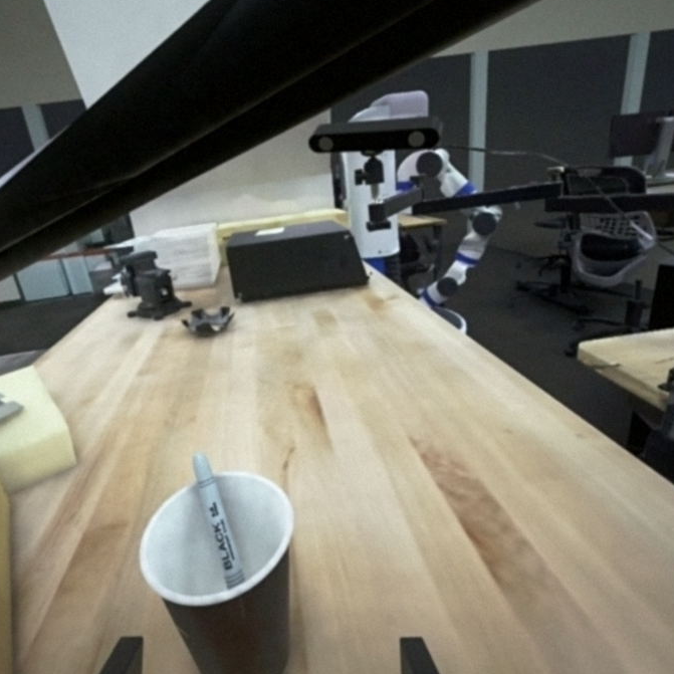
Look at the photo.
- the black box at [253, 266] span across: 323 mm
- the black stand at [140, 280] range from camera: 1004 mm
